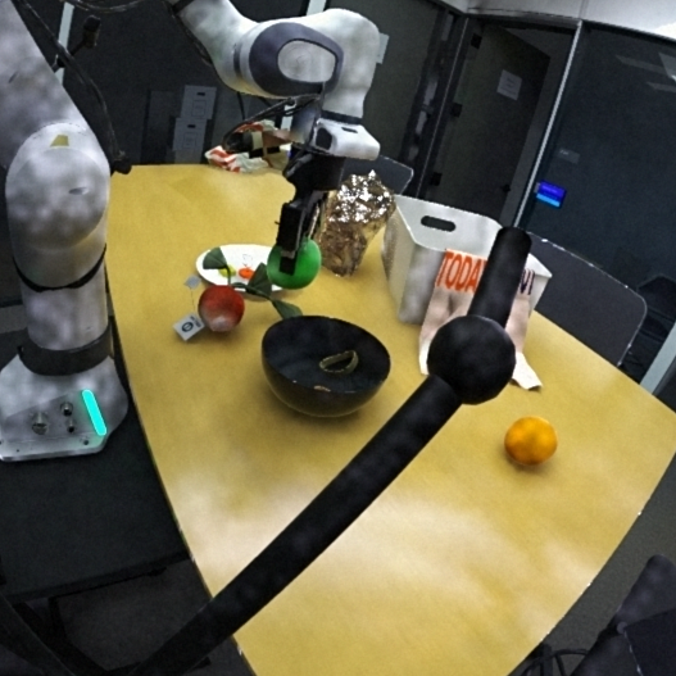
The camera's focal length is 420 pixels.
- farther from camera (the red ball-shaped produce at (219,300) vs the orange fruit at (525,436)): the red ball-shaped produce
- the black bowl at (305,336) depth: 0.62 metres
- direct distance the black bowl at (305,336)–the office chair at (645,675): 0.79 metres
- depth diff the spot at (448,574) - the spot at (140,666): 0.24 metres
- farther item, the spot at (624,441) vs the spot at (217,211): the spot at (217,211)
